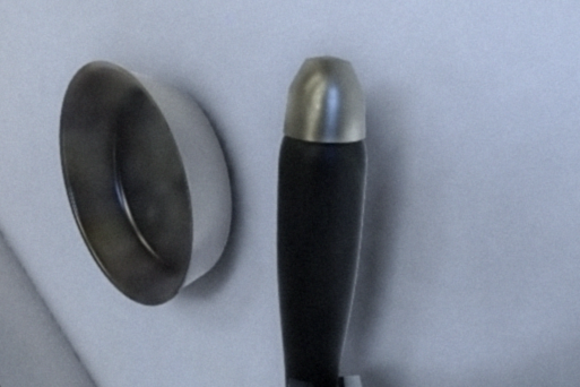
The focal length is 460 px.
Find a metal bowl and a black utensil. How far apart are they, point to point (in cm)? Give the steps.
Metal bowl: pixel (143, 178), depth ~ 21.0 cm
Black utensil: pixel (332, 115), depth ~ 9.9 cm
Gap across the image ~ 8.5 cm
Depth gap = 21.0 - 9.9 = 11.1 cm
Distance = sqrt(gap across the image**2 + depth gap**2) = sqrt(8.5**2 + 11.1**2) = 14.0 cm
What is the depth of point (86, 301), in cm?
29.4
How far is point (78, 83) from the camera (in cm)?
18.1
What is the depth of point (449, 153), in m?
0.12
